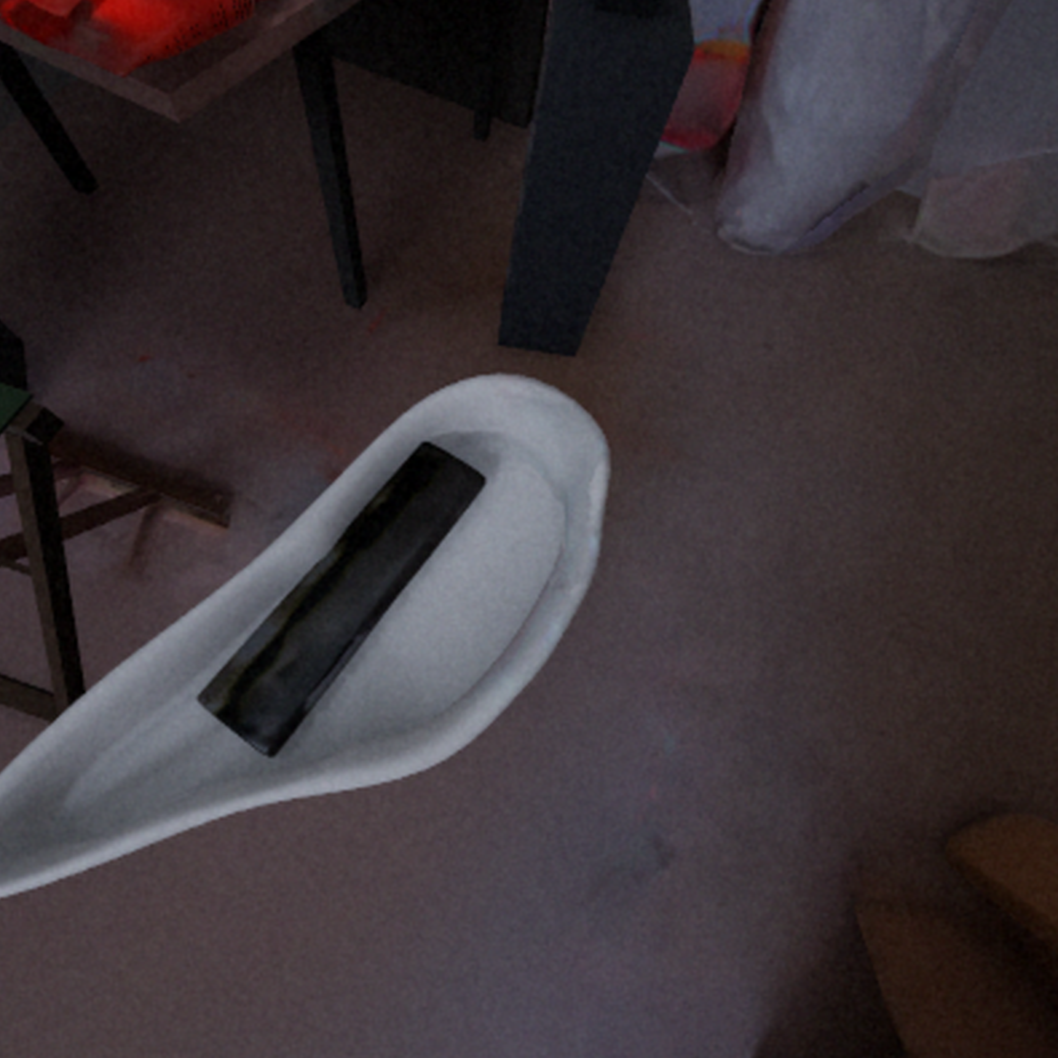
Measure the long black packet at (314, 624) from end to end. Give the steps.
Physical span ≈ 32.3 cm
Edge pixels: (233, 730), (449, 452)
Span in pixels = √((449 - 233)² + (730 - 452)²) = 352 px
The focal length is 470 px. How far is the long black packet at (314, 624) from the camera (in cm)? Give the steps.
Distance = focal length × physical span / span in pixels = 470 × 32.3 / 352 = 43.1 cm
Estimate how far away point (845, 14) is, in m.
0.73
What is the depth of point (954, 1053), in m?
0.44
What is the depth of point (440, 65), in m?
1.02
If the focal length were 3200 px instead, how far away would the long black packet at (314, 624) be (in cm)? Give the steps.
Distance = focal length × physical span / span in pixels = 3200 × 32.3 / 352 = 293.6 cm
